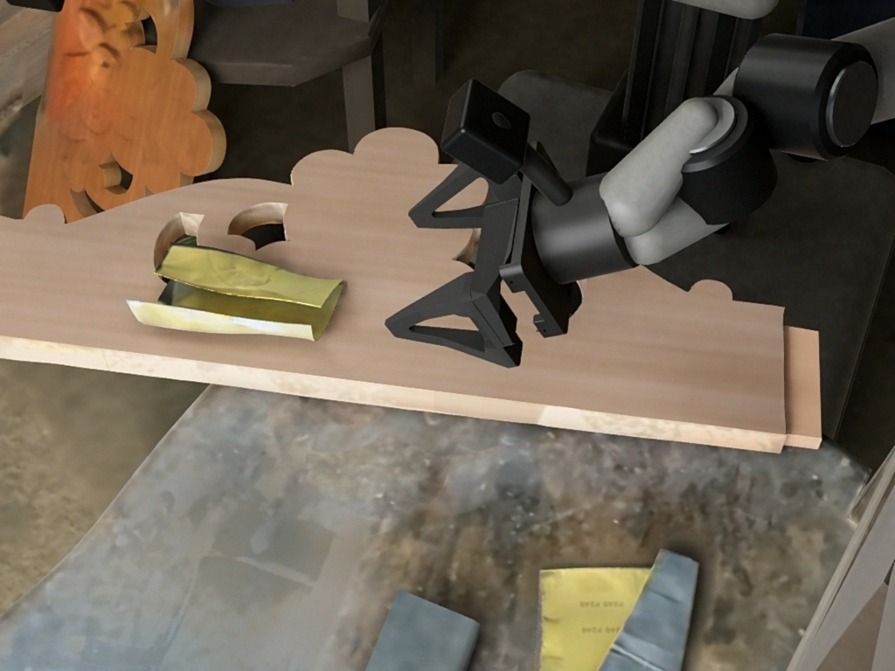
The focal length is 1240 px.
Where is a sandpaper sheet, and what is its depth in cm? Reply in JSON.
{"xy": [662, 649], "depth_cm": 69.7}
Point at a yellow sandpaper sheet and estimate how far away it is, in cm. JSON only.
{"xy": [581, 621], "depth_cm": 71.1}
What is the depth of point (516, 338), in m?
0.721
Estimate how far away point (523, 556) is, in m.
0.740
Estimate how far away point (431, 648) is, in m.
0.686
